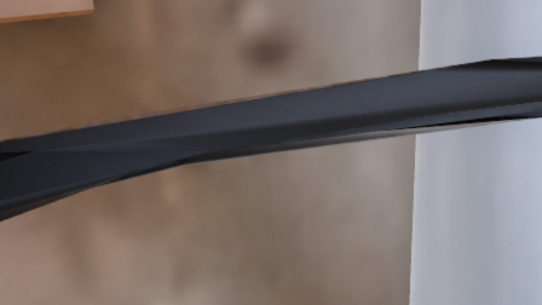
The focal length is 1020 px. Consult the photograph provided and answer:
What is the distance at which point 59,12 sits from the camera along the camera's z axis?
139mm

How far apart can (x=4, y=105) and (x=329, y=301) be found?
0.219 ft

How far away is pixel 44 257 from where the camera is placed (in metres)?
0.182

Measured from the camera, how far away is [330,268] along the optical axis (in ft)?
0.596

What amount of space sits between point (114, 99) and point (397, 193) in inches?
2.06

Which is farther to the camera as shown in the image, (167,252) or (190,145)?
(167,252)

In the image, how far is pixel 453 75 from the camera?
0.219 feet

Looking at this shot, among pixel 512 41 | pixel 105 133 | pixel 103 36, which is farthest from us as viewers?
pixel 103 36

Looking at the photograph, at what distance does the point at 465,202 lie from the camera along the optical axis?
134 mm

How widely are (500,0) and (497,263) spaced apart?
3.4 centimetres

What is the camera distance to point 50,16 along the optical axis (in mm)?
137

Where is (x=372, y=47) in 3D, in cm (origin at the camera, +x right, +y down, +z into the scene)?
(1.8, -1.8, 17.6)

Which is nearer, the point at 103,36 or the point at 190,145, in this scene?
the point at 190,145

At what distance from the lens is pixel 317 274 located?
182 millimetres

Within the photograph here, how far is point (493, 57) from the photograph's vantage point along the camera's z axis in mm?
129

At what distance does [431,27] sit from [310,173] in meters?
0.050

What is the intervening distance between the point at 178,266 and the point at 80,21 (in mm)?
46

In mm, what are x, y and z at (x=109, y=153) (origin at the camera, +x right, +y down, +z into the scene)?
(-10, 0, 62)

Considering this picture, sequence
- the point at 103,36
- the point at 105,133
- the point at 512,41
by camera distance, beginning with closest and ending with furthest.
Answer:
the point at 105,133 → the point at 512,41 → the point at 103,36

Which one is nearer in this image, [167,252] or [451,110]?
[451,110]

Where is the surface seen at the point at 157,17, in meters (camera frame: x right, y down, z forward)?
(-0.019, -0.023, 0.176)

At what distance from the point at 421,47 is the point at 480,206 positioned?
0.078 feet

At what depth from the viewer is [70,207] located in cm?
18.1
